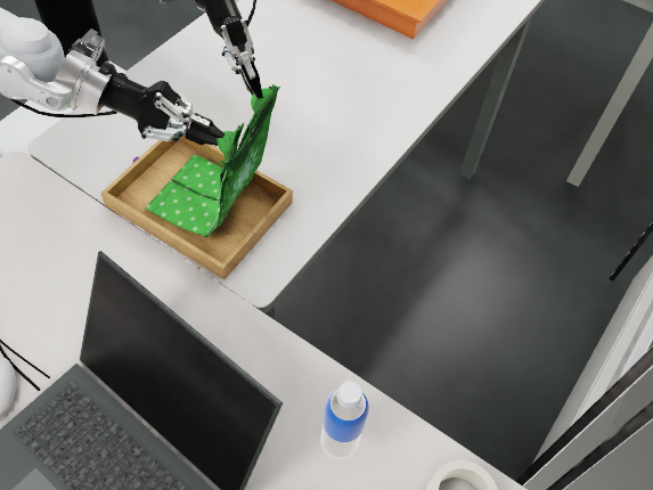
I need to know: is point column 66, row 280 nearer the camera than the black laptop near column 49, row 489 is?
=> nope
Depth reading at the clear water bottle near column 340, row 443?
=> 1.05 m
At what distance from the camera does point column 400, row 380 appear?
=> 2.00 m
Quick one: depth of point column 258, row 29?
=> 1.65 m
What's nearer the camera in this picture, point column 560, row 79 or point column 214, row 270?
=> point column 214, row 270
